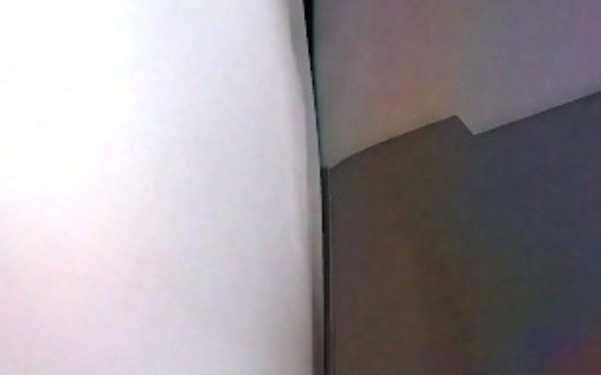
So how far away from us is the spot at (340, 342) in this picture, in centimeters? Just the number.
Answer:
17.2
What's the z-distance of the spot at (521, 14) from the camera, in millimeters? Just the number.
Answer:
173
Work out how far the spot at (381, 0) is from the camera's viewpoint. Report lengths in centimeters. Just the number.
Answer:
16.2
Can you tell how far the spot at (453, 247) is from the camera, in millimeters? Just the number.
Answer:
189
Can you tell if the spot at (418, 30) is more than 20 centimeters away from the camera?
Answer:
no
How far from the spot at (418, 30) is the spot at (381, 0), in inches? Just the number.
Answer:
0.5
